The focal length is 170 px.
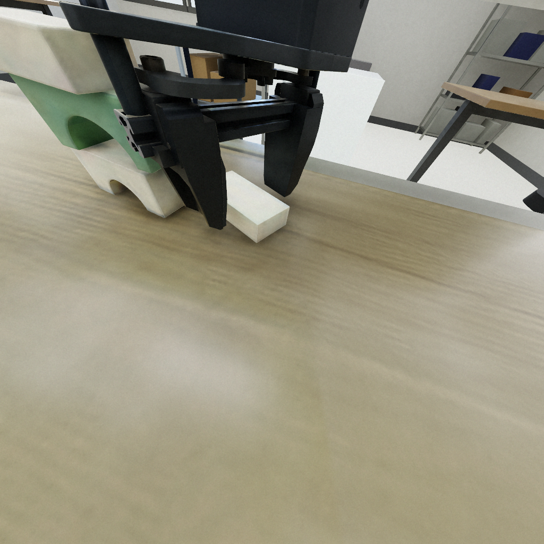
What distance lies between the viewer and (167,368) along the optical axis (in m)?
0.07

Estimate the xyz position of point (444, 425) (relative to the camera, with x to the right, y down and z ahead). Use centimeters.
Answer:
(6.6, 5.9, 6.5)

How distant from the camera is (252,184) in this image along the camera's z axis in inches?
4.75

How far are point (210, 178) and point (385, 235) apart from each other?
0.417 feet

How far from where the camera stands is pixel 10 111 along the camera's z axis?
18.1 centimetres

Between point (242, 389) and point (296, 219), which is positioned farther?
point (296, 219)

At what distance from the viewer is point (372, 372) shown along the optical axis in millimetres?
73

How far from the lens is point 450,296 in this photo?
101mm

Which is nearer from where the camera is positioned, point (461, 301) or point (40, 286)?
point (40, 286)

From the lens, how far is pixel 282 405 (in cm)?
6.3

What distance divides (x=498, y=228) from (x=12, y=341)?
1.055 ft

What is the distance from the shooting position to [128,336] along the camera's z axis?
2.77 inches

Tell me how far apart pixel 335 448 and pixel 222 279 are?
8.1 centimetres

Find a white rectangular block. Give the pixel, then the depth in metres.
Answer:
[243,202], 0.107 metres

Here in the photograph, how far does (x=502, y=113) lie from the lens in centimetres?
104.5

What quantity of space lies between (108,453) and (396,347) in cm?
11.4

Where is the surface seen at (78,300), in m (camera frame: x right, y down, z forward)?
(-0.087, 0.013, 0.076)

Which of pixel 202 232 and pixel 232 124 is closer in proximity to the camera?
pixel 232 124
